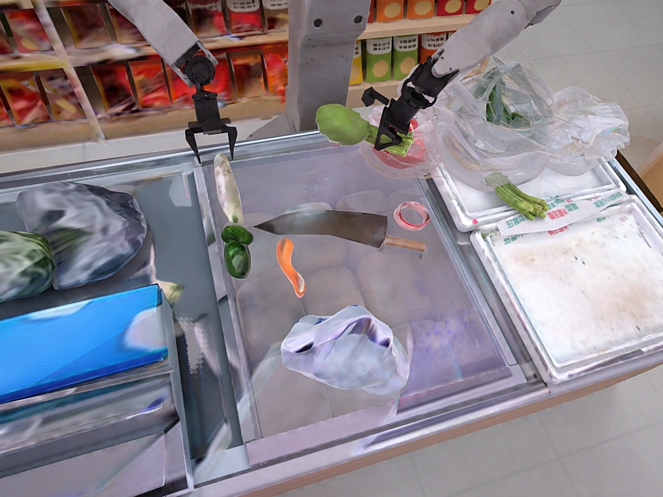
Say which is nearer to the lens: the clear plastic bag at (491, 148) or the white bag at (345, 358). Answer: the white bag
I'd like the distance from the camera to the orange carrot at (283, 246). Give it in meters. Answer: 1.21 m
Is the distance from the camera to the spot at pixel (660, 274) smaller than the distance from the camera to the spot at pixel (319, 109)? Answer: nope
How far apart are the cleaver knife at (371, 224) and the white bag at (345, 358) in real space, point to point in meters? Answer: 0.51 m
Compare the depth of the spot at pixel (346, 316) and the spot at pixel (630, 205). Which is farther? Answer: the spot at pixel (630, 205)
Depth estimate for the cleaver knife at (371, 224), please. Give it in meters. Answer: 1.33 m
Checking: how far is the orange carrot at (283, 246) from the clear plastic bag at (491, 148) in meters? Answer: 0.65 m
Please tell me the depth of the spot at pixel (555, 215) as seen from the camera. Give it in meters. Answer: 1.37 m
